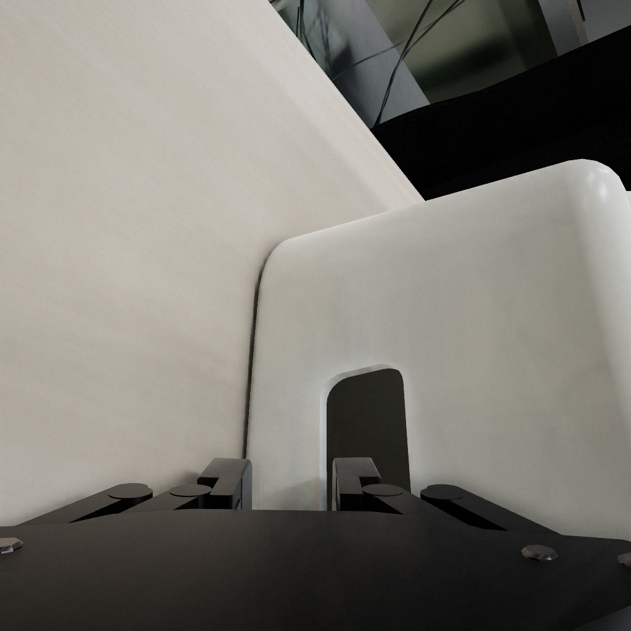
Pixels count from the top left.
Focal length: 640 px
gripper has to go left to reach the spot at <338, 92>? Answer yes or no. No
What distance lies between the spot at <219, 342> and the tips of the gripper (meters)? About 0.043 meters
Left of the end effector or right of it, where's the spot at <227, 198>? Left
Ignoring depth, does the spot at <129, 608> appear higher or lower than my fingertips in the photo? Lower
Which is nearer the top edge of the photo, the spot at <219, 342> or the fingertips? The spot at <219, 342>
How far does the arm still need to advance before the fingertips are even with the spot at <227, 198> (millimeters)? About 41 millimeters
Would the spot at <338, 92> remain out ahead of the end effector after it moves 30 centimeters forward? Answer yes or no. No
